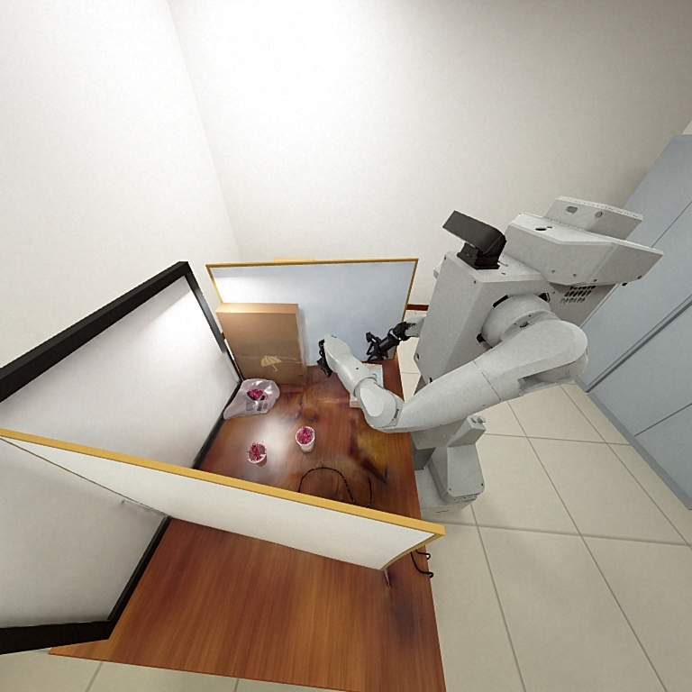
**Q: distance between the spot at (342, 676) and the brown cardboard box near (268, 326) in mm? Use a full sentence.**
The actual distance between the spot at (342, 676) and the brown cardboard box near (268, 326) is close to 1002 mm.

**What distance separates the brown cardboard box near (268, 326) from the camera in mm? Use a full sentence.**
The brown cardboard box near (268, 326) is at a depth of 941 mm.

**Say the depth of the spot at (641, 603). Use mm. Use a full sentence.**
In this image, the depth of the spot at (641, 603) is roughly 1139 mm.

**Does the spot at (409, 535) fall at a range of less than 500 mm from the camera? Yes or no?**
yes

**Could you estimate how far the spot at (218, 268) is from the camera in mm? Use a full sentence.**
In camera coordinates, the spot at (218, 268) has a depth of 857 mm.

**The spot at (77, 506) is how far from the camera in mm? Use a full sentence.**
From the look of it, the spot at (77, 506) is 499 mm from the camera.

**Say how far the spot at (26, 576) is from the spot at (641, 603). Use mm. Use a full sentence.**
In the real scene, the spot at (26, 576) and the spot at (641, 603) are separated by 2364 mm, point to point.

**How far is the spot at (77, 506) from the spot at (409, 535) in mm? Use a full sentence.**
The 3D distance between the spot at (77, 506) and the spot at (409, 535) comes to 710 mm.

